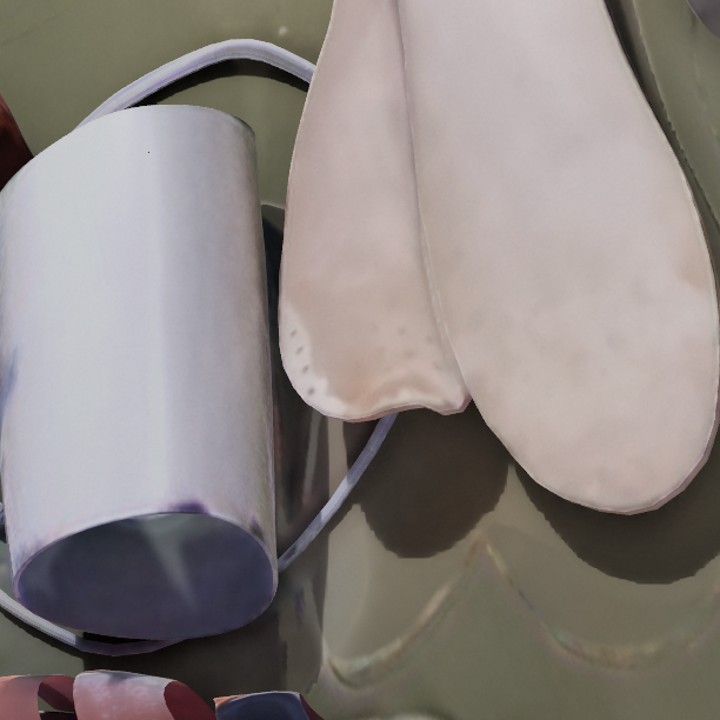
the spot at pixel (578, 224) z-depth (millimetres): 875
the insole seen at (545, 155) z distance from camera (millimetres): 882
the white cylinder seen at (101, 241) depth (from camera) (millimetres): 887
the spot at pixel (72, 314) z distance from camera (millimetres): 883
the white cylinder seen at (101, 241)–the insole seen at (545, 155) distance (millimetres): 121
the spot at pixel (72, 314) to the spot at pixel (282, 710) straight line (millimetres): 130
